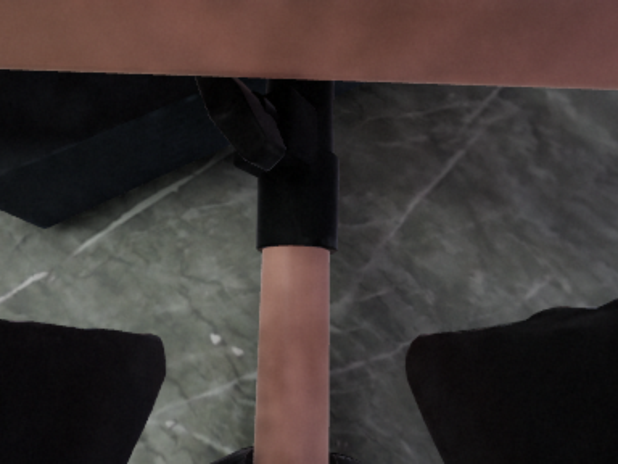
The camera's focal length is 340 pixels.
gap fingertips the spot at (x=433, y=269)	10 centimetres.
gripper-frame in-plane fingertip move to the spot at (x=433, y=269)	Right by 7 centimetres and down by 2 centimetres.
